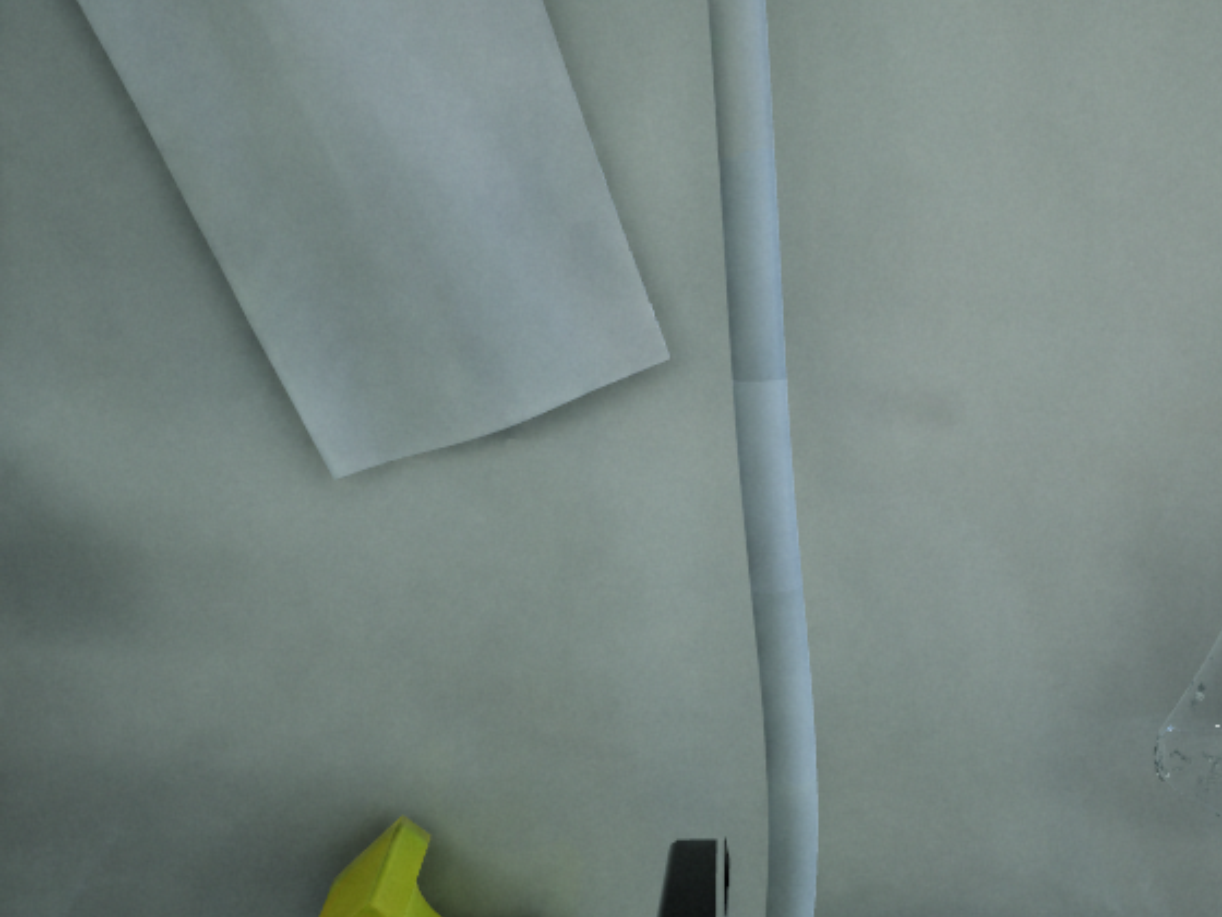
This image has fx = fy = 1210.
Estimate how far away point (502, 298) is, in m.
0.26
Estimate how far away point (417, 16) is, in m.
0.23
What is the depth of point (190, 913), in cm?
34.2
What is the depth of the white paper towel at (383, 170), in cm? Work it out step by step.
Actual size ≈ 8.4 cm
Edge pixels: (203, 235), (577, 101)
Size in the image = √((577 − 203)² + (235 − 101)²) = 397 px
Distance from the camera = focal length × actual size / size in the image = 1210 × 8.4 / 397 = 25.6 cm
